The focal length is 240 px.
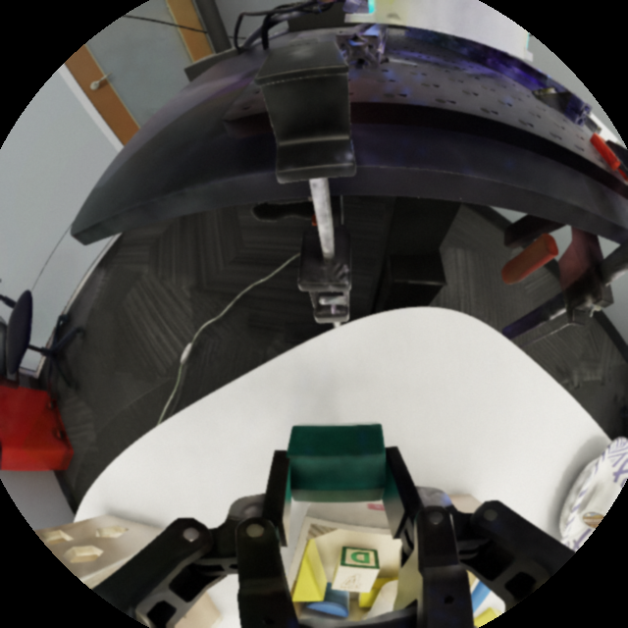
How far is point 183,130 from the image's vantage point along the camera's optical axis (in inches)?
4.61

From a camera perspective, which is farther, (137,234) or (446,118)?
(137,234)

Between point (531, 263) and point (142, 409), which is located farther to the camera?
point (142, 409)

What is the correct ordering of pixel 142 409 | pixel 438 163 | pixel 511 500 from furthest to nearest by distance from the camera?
pixel 142 409
pixel 511 500
pixel 438 163

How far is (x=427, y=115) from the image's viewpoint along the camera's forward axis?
7.6cm

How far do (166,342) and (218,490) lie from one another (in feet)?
3.42

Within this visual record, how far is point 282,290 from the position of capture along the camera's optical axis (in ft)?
3.30

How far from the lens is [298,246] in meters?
1.07

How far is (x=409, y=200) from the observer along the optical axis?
0.754 feet

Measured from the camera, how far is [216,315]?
1013 mm

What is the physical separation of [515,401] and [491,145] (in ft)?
0.66

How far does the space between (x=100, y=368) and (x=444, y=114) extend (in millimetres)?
1674

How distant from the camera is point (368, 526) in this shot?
0.10 metres

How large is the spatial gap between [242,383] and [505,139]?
0.813 ft

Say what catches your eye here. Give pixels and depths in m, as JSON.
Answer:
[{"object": "letter block", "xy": [354, 577], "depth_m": 0.100}, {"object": "dark green block", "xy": [332, 452], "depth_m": 0.086}, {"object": "chair", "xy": [72, 332], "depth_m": 1.049}, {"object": "yellow wedge", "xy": [310, 570], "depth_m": 0.107}, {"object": "blue block", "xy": [329, 588], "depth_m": 0.111}]

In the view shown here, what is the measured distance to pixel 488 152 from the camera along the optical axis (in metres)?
0.07

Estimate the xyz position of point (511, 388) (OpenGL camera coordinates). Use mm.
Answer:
(175, -65, -159)

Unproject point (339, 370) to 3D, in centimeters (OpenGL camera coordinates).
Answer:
(2.0, -4.5, -18.9)
